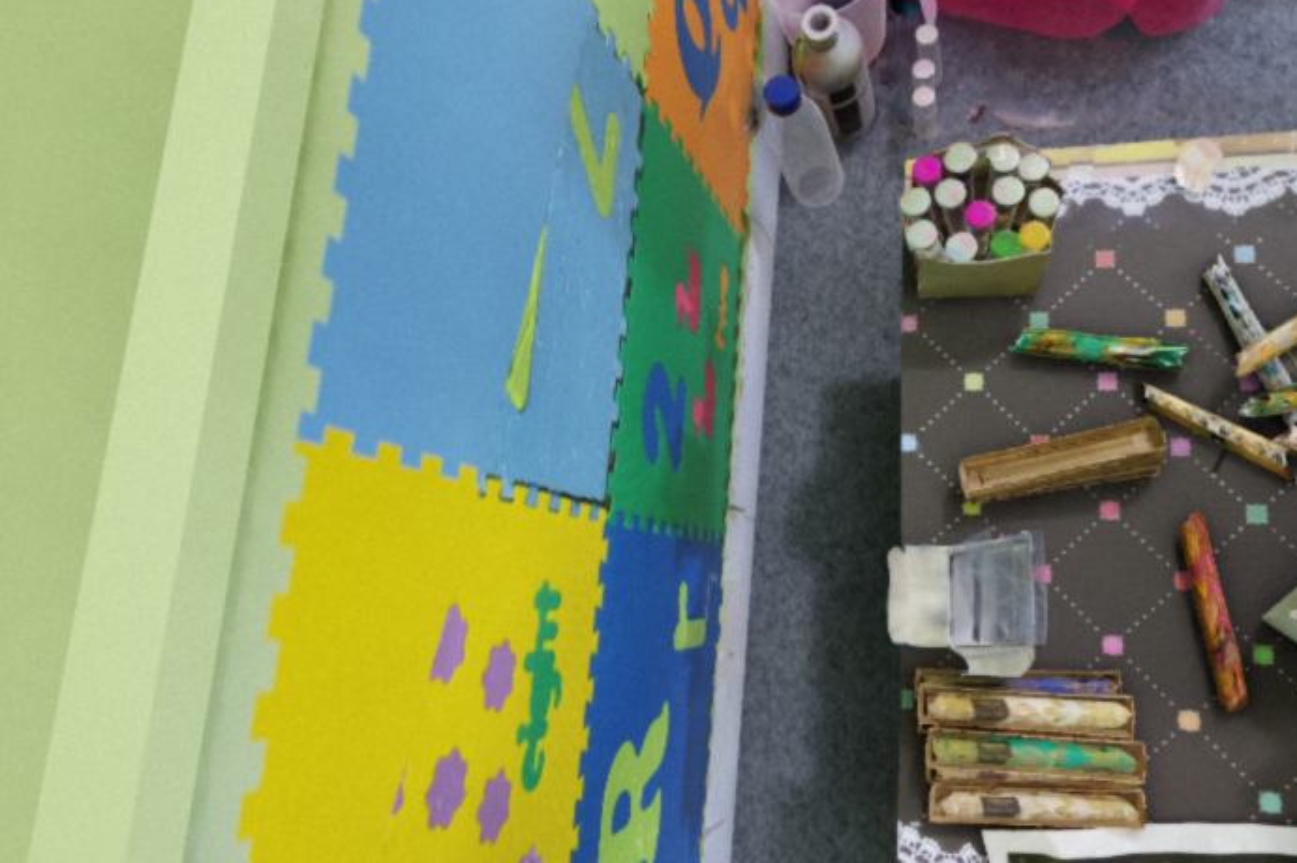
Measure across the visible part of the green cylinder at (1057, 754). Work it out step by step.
Actual size ≈ 13.1 cm
Opposite edges: (933, 746), (1135, 760)
Size in pixels = √((1135 - 933)² + (760 - 746)²) = 202 px
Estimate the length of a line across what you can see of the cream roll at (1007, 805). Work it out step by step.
Actual size ≈ 13.2 cm
Opposite edges: (934, 804), (1133, 807)
Size in pixels = √((1133 - 934)² + (807 - 804)²) = 199 px
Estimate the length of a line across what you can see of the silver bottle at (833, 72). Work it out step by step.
Actual size ≈ 7.0 cm
Opposite edges: (798, 79), (866, 66)
Size in pixels = √((866 - 798)² + (79 - 66)²) = 69 px
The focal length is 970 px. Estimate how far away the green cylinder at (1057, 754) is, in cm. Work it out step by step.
Distance = focal length × actual size / size in pixels = 970 × 13.1 / 202 = 62.9 cm
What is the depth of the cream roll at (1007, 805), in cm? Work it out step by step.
Distance = focal length × actual size / size in pixels = 970 × 13.2 / 199 = 64.3 cm
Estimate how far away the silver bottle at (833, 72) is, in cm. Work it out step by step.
Distance = focal length × actual size / size in pixels = 970 × 7.0 / 69 = 98.4 cm
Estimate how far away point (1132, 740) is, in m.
0.67
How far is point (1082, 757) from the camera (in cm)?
65.3
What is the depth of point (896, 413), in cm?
102.0
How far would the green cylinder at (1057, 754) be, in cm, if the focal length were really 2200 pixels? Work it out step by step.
Distance = focal length × actual size / size in pixels = 2200 × 13.1 / 202 = 142.7 cm
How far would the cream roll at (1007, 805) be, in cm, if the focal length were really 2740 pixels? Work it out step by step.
Distance = focal length × actual size / size in pixels = 2740 × 13.2 / 199 = 181.7 cm
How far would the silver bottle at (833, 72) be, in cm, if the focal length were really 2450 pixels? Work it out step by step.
Distance = focal length × actual size / size in pixels = 2450 × 7.0 / 69 = 248.6 cm
